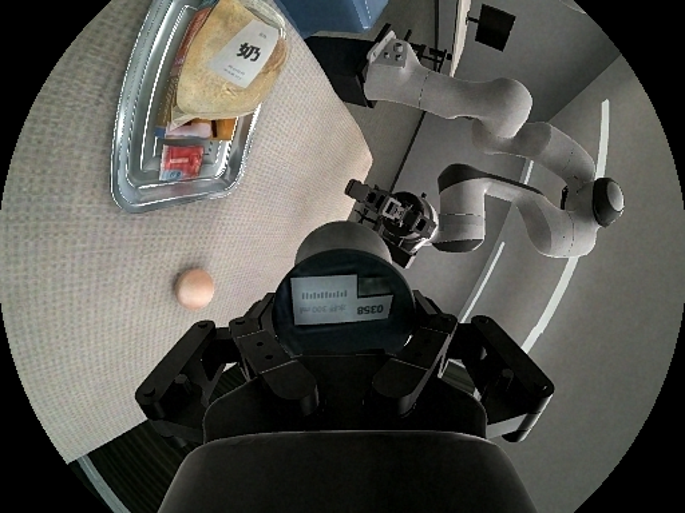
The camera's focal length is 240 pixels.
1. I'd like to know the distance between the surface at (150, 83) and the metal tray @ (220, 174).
roughly 6.2 inches
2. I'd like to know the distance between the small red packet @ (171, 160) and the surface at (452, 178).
roughly 17.7 inches
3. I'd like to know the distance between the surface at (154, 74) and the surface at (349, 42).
roughly 21.2 inches
